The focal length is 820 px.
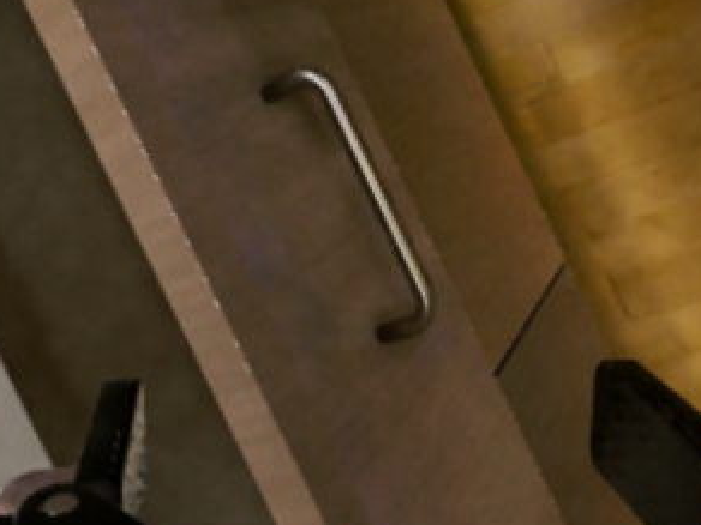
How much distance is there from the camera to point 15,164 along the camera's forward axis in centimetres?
44.0

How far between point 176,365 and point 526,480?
0.182m

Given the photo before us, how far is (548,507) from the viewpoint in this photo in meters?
0.397

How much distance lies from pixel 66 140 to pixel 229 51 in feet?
0.535

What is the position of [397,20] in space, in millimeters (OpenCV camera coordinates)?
(43, -231, 776)

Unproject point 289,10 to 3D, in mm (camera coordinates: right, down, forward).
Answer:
(-26, -107, 339)

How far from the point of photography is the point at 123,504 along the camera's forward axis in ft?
0.383

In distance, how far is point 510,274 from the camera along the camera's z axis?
806 millimetres

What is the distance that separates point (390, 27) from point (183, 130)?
0.535 metres

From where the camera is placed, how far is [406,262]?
0.992ft

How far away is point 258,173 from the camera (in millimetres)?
287

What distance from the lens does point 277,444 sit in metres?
0.260

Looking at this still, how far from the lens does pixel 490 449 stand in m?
0.368

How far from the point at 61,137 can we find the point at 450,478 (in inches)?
10.10

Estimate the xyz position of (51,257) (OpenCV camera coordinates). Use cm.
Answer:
(-17.1, -0.2, 45.3)

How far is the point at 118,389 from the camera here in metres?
0.144

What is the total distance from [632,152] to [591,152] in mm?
43

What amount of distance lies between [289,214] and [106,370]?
0.221 m
